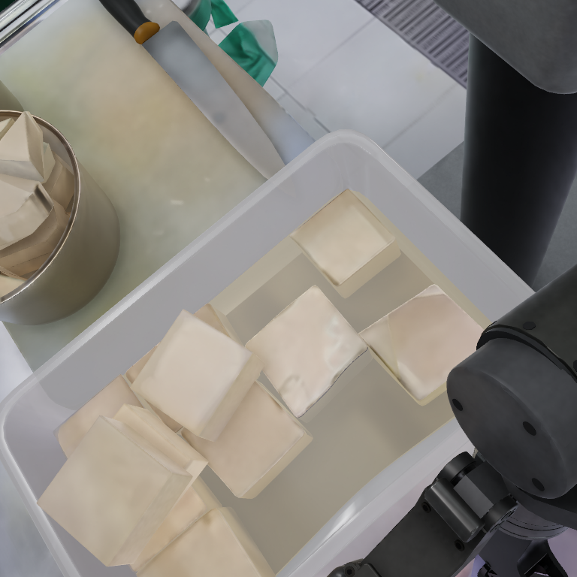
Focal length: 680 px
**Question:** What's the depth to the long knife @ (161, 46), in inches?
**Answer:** 27.3 in

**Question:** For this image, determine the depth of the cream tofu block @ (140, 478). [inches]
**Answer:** 17.9 in

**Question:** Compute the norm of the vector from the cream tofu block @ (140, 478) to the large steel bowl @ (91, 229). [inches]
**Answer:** 8.7 in

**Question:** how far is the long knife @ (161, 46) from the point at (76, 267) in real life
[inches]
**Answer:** 10.6 in

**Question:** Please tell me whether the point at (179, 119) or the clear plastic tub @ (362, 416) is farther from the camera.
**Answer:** The point at (179, 119)

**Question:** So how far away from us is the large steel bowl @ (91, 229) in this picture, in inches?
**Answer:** 22.4 in

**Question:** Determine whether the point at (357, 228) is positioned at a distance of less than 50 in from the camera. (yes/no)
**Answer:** Yes

